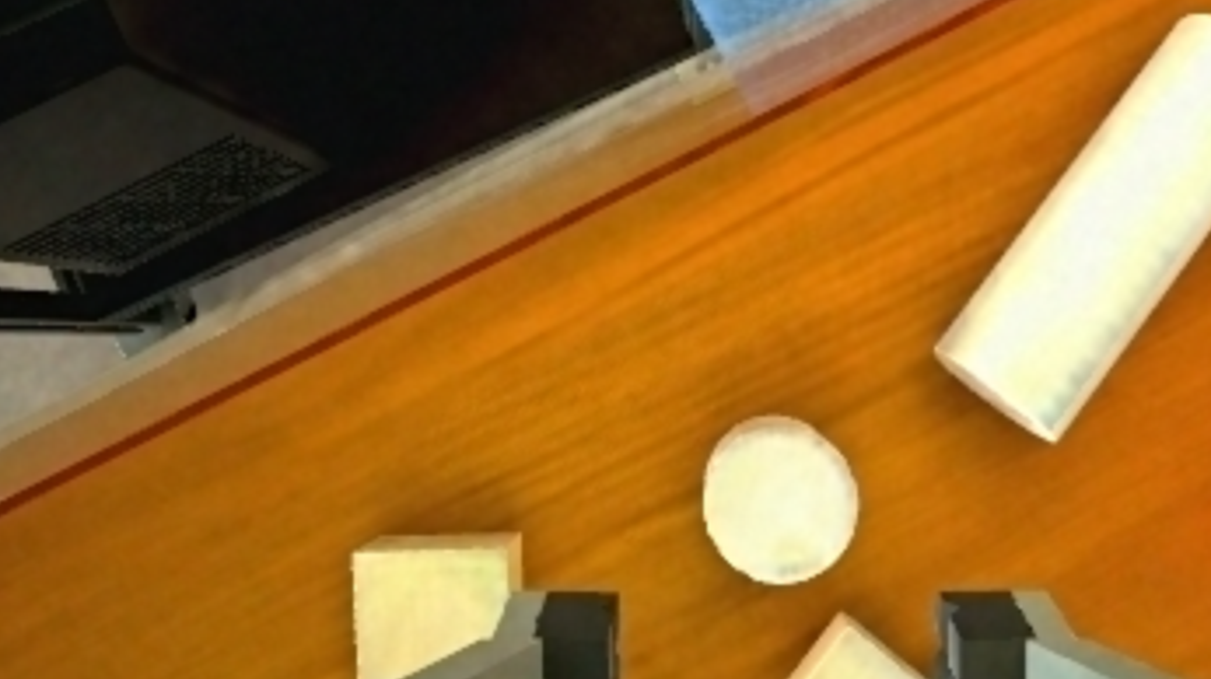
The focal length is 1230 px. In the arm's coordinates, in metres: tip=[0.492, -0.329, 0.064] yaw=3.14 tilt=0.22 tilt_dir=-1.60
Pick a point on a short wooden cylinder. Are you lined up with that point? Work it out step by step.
Short wooden cylinder: at (778, 512)
Going straight down, the gripper lands at: (760, 561)
Error right in the image ≈ 0.004 m
Error up in the image ≈ 0.009 m
Image right, in the arm's axes = (cos(yaw), sin(yaw)) = (cos(3.14), sin(3.14)) = (-1.000, 0.002)
Image up, in the arm's axes = (-sin(yaw), cos(yaw)) = (-0.002, -1.000)
Move = error right × image right + error up × image up = 0.004 × (-1.000, 0.002) + 0.009 × (-0.002, -1.000) = (-0.004, -0.009) m
Goal = tip + move = (0.492, -0.329) + (-0.004, -0.009) = (0.488, -0.338) m
Length of the move = √((-0.004)² + (-0.009)²) = 0.010 m
Lined up (within 0.02 m)? 0.010 < 0.02, so yes
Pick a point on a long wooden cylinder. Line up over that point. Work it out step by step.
Long wooden cylinder: at (1177, 138)
Going straight down, the gripper lands at: (760, 561)
Error right in the image ≈ 0.083 m
Error up in the image ≈ 0.080 m
Image right, in the arm's axes = (cos(yaw), sin(yaw)) = (cos(3.14), sin(3.14)) = (-1.000, 0.002)
Image up, in the arm's axes = (-sin(yaw), cos(yaw)) = (-0.002, -1.000)
Move = error right × image right + error up × image up = 0.083 × (-1.000, 0.002) + 0.080 × (-0.002, -1.000) = (-0.083, -0.080) m
Goal = tip + move = (0.492, -0.329) + (-0.083, -0.080) = (0.409, -0.409) m
Length of the move = √((-0.083)² + (-0.080)²) = 0.115 m
Lined up before moving (within 0.02 m)? 0.115 ≥ 0.02, so no
